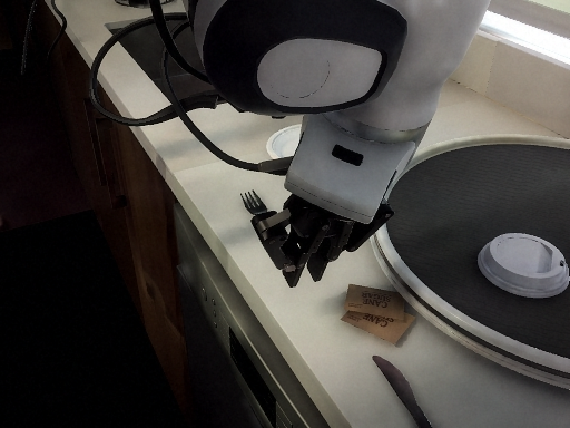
Estimate the distance from the camera to the dark plastic knife at pixel (393,379). In cm, please. Format: JSON
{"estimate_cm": 52.5}
Compute the depth of the black plastic fork at pixel (263,205) in camera coordinates. In cm, please. Format: JSON
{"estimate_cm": 75.0}
Please report the distance between the lens and the brown sugar packet at pixel (361,294). In cm, please. Format: JSON
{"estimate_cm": 60.9}
Judging from the image, how far is the brown sugar packet at pixel (361,294) from the dark plastic knife at pixel (393,379) (cm)? Format: JSON
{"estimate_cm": 10.8}
Which lies at a shorter distance from the camera: pixel (30,365) or pixel (402,353)? Format: JSON
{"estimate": "pixel (402,353)"}
Is pixel (394,336) out past 100 centimetres from the camera? Format: JSON
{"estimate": false}
From the black plastic fork at pixel (263,205), how far is pixel (87,365) (cm)? Format: JSON
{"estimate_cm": 111.7}
